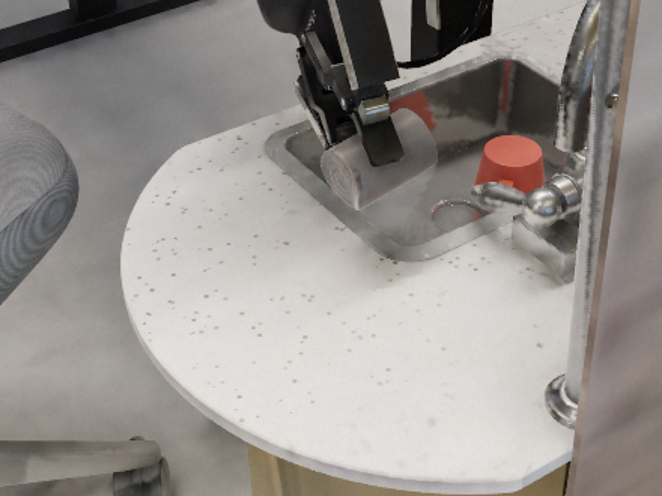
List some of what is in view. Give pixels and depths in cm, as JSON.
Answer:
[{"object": "tap lever", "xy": [554, 200], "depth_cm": 76.0}]

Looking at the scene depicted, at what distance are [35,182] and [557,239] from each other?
1.690ft

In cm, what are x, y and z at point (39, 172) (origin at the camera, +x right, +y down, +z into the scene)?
(-26.5, -6.9, 111.0)

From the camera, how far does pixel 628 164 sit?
0.55 meters

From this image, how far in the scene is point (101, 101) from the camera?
2.03 metres

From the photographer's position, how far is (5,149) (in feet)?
3.71

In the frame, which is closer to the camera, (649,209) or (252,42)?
(649,209)

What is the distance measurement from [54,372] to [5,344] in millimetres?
88

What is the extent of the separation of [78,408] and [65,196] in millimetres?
437

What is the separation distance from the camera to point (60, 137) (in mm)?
1944

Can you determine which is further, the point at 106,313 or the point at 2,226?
the point at 106,313

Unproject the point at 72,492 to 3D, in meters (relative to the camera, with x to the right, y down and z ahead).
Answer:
(-0.289, 0.273, 1.373)

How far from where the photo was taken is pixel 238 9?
2.28m

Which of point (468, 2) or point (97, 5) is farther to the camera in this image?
point (97, 5)

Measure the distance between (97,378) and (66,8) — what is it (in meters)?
1.01

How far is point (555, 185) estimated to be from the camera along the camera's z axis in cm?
76.8

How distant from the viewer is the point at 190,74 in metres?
2.09

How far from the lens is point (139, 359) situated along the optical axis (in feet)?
5.05
